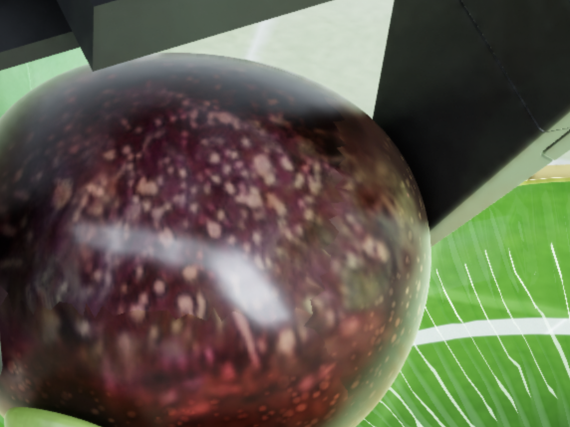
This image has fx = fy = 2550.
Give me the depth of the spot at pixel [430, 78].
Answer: 33.5cm.
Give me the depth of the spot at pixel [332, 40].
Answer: 53.2cm.
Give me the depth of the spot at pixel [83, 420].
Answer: 31.8cm.
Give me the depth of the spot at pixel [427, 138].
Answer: 33.9cm.
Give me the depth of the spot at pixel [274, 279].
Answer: 31.7cm.
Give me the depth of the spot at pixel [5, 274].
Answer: 32.2cm.
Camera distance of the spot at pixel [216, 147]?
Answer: 31.7cm.
